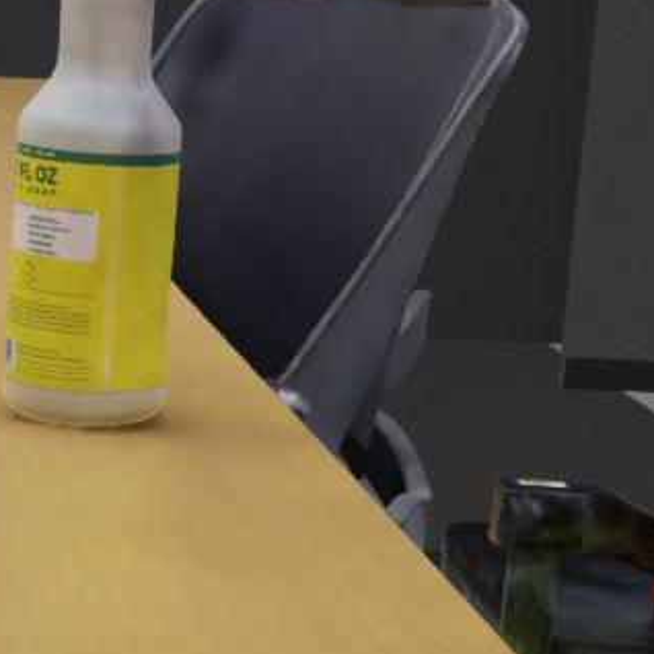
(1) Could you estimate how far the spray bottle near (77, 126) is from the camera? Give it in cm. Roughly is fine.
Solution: 116
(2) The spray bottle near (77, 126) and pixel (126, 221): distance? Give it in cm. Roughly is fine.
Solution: 4
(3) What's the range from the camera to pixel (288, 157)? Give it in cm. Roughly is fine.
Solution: 178
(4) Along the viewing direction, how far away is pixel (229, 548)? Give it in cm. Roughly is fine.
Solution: 100
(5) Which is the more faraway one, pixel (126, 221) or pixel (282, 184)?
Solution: pixel (282, 184)
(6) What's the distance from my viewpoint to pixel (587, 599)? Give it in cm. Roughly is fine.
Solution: 104
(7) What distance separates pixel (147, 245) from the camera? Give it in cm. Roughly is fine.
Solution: 118
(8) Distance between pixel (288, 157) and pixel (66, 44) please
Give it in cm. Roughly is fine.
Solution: 61
